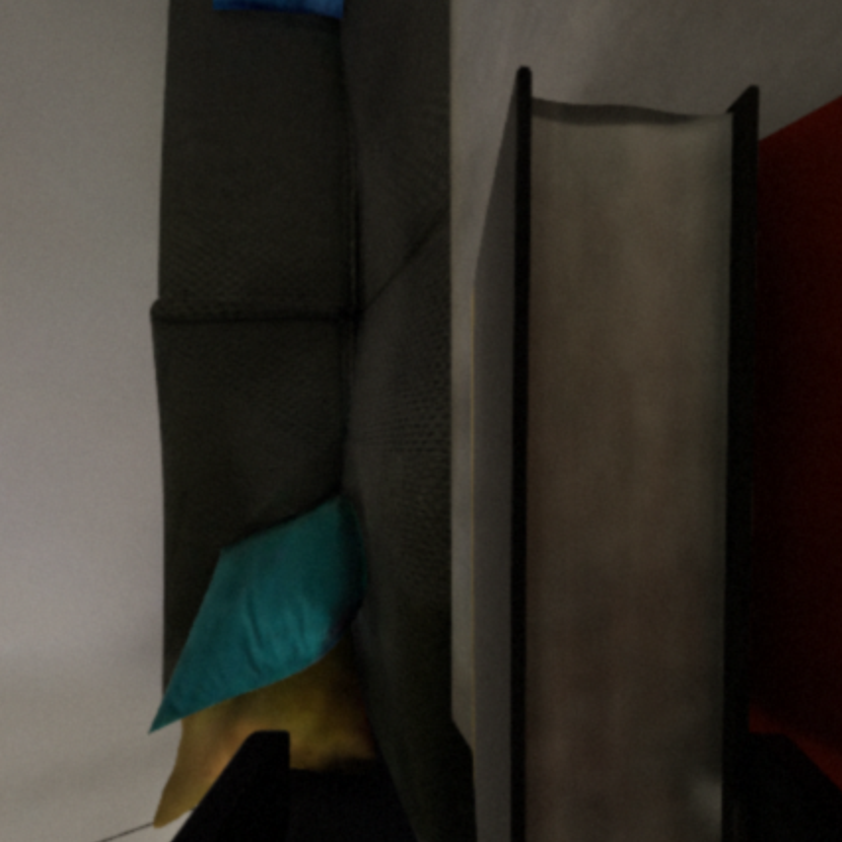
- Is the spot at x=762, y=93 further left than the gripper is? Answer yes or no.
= no
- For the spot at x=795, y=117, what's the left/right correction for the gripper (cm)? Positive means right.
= +8.9
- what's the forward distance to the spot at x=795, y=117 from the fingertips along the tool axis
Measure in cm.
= 3.4
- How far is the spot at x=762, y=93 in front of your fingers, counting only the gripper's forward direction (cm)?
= 4.2
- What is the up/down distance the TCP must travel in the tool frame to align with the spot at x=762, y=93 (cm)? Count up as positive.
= +17.5
